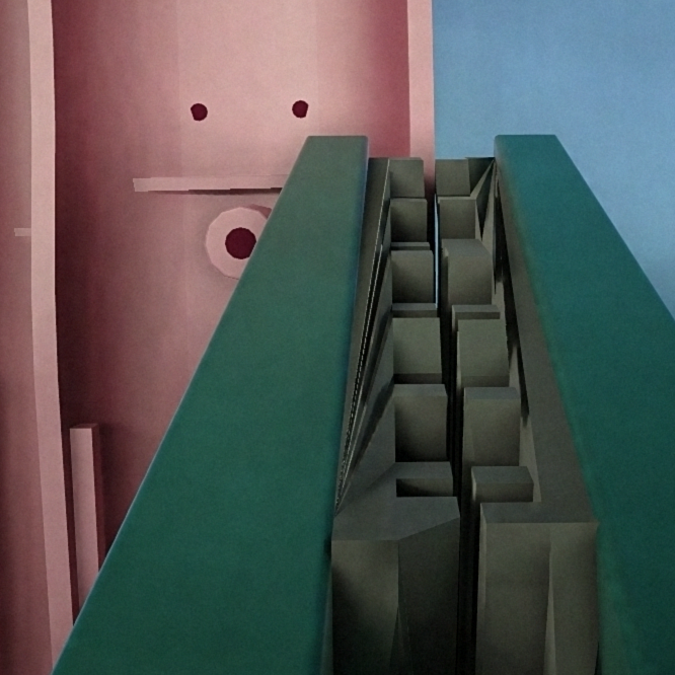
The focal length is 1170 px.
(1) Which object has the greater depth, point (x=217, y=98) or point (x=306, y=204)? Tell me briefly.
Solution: Point (x=217, y=98) lies farther out.
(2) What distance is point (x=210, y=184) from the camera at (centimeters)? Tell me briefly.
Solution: The depth is 9.0 cm.
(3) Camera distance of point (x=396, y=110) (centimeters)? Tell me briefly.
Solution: Point (x=396, y=110) sits about 8.6 cm away.
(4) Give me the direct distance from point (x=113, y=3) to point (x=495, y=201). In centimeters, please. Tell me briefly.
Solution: Just about 3.9 cm.
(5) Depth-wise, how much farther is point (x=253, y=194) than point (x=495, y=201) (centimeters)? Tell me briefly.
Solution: Something like 2.6 cm.
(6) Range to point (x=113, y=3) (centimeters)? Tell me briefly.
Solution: I'd estimate 8.9 cm.
